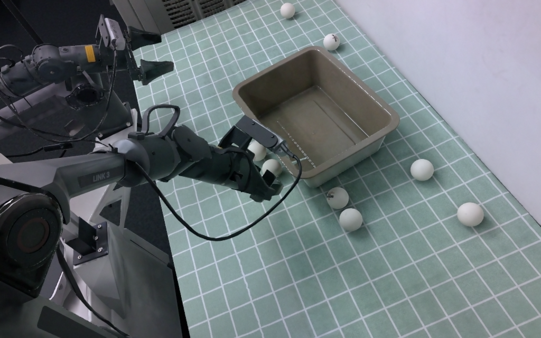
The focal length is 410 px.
Looking through the camera, the brown box located at (322,102) is about 37 in away.
Measured from the camera, the closer of the spot at (538,36) and the white table tennis ball located at (471,214) is the spot at (538,36).
From the lens, the spot at (167,255) is about 57 in away.
The picture puts the spot at (61,103) at a depth of 34 in.
